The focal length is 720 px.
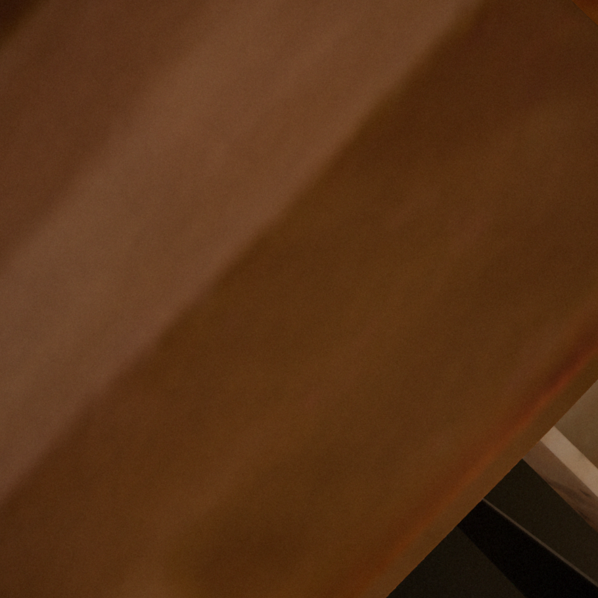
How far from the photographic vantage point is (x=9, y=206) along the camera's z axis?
231 mm

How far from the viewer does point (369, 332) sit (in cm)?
22.8

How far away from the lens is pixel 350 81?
0.771ft

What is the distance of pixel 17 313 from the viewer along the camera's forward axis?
228 mm

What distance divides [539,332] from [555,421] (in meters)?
0.028

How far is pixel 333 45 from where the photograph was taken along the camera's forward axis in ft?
0.774

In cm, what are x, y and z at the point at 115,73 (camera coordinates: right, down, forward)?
(-5.9, -7.3, 23.5)

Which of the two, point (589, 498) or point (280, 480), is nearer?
point (280, 480)

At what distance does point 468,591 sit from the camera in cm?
106.7

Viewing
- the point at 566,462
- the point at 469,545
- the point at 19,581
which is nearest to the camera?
the point at 19,581

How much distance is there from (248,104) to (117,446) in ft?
0.384

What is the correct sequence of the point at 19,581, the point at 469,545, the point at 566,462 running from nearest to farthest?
1. the point at 19,581
2. the point at 566,462
3. the point at 469,545

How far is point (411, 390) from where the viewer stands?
227mm

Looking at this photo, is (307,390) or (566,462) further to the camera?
(566,462)

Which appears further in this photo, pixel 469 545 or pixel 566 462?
pixel 469 545

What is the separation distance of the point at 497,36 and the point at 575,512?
0.996 metres

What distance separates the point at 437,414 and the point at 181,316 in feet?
0.285

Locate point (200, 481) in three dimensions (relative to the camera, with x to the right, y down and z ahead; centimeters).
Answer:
(-3.1, 5.8, 22.4)

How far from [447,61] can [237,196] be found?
0.079 m

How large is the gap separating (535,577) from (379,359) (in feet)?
1.116

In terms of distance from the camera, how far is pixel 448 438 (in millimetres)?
226

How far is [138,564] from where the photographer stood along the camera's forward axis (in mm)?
222

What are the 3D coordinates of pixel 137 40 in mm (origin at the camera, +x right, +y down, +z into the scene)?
(-52, -83, 236)
